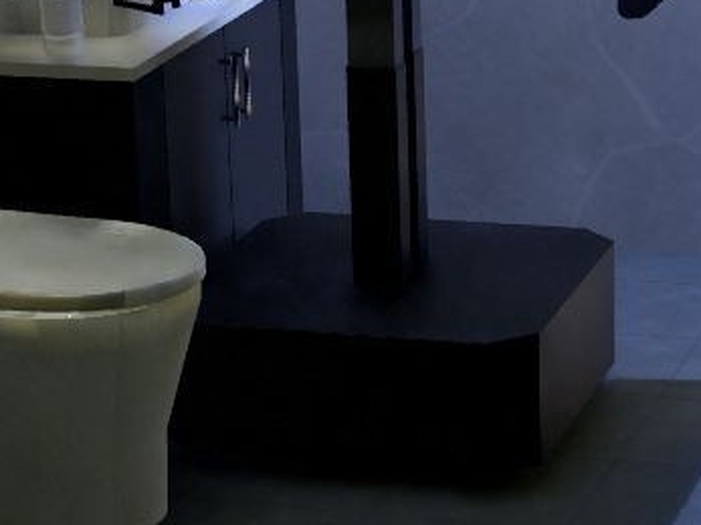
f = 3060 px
> How far away from the viewer does the point at column 150, row 281 sit? Round it. Use a full sentence.
From the lens, the point at column 150, row 281 is about 14 feet away.
> Guess how far the point at column 473, row 87 is from the lens. Round it. Use a full sentence.
Relative to the camera, the point at column 473, row 87 sits at a depth of 19 feet.
> Compute the depth of the toilet seat lid located at column 25, row 275 in camera coordinates. Round it. Use a full sentence.
In camera coordinates, the toilet seat lid located at column 25, row 275 has a depth of 14 feet.
> The point at column 35, row 144 from the point at column 473, row 87, distance? Round it. Use a full sentence.
A straight line from the point at column 35, row 144 to the point at column 473, row 87 would be 4 feet long.
> Distance from camera to the point at column 35, row 144: does it exceed 8.4 feet? True or false?
true
> how far is the toilet seat lid located at column 25, row 275 from the point at column 471, row 384 in real life
Round it. Use a full sentence.
The 3D distance between the point at column 471, row 384 and the toilet seat lid located at column 25, row 275 comes to 2 feet.
